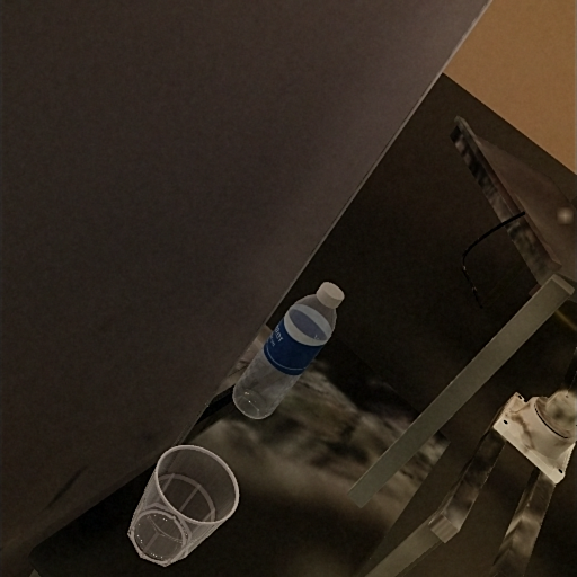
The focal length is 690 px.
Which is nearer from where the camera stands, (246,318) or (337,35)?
(337,35)

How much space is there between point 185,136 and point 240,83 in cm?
3.9

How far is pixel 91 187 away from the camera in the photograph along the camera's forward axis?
1.035 ft

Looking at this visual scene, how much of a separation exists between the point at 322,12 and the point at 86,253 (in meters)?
0.175

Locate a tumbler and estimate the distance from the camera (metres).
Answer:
[193,482], 0.680 metres

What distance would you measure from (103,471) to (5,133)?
1.565 ft

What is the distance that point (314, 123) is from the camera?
451mm

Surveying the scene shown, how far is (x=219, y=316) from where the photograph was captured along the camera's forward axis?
587 mm

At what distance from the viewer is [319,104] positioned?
0.435 meters

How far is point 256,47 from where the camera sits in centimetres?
33.5

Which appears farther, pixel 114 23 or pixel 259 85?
pixel 259 85

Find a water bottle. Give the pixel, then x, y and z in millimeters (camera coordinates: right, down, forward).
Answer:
[305,326], at (20, 43, 786)

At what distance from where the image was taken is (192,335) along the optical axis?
1.870 feet

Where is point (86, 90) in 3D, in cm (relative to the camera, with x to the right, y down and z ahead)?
(-7.9, -7.7, 26.7)

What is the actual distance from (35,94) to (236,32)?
105 mm

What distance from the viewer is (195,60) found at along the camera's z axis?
305mm

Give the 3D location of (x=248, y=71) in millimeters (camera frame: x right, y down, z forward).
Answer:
(-20, -109, 345)

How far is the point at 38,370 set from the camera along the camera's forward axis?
407 millimetres

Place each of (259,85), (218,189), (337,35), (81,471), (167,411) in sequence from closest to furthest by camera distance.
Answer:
(259,85) → (337,35) → (218,189) → (81,471) → (167,411)
